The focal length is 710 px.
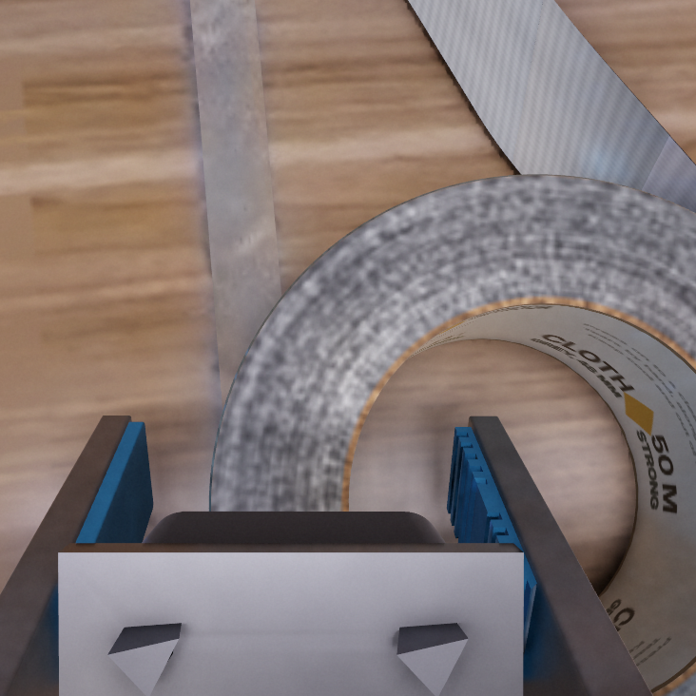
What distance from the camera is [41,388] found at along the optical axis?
18.1 centimetres

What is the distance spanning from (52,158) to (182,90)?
0.131 feet

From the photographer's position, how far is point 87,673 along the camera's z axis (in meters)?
0.04

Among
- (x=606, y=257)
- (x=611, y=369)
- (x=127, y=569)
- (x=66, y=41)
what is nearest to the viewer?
(x=127, y=569)

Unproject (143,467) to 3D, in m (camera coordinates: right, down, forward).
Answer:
(-0.041, 0.024, 0.140)

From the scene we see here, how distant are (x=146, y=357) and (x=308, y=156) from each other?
0.07 meters

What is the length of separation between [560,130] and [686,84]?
0.141ft

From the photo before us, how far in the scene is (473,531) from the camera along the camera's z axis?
0.13 m

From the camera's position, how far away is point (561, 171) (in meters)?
0.19

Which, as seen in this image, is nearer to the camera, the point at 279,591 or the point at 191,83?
the point at 279,591

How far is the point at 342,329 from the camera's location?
0.456 feet

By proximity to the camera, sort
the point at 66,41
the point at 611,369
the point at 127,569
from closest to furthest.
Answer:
the point at 127,569 → the point at 611,369 → the point at 66,41

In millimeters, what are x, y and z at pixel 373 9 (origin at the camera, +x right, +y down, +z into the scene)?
(7, -95, 202)

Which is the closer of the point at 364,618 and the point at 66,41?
the point at 364,618

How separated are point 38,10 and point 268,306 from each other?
10.6cm

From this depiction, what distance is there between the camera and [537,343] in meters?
0.18

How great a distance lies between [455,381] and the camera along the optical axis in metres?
0.19

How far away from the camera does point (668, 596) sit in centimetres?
15.8

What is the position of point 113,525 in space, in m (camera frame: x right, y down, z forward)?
(-0.040, 0.030, 0.118)

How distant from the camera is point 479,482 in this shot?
5.07 inches

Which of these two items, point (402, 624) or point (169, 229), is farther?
point (169, 229)

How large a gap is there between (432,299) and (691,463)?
7.1 cm

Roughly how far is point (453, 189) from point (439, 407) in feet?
0.21
